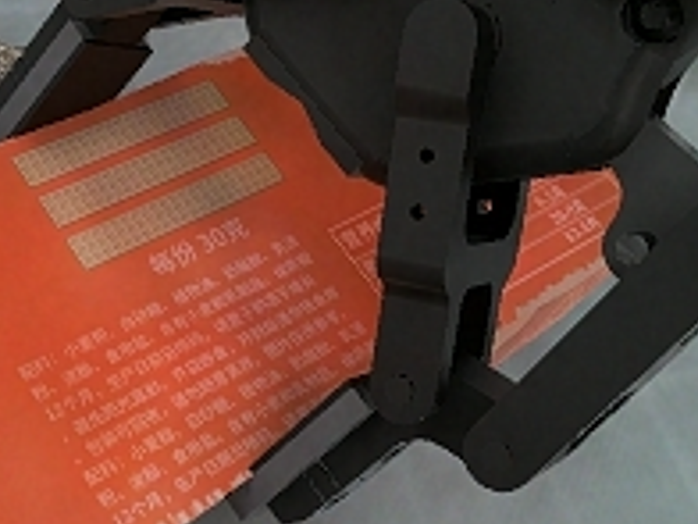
The distance from the camera to point (211, 48) is 34.3 cm.
The distance from point (211, 48) to point (446, 122) is 16.6 cm.
The z-distance from the camera to point (493, 240) is 21.2 cm.
Comparing point (446, 122) and point (158, 322), the more distant object is point (158, 322).
The z-distance from the camera to point (300, 465) is 21.4 cm.
From the look of it, point (365, 87) is 20.3 cm from the camera.
Seen from the camera, point (290, 458) lies at a depth of 21.5 cm.
A string stretched from point (493, 240) to point (300, 465) would measure 5.2 cm.
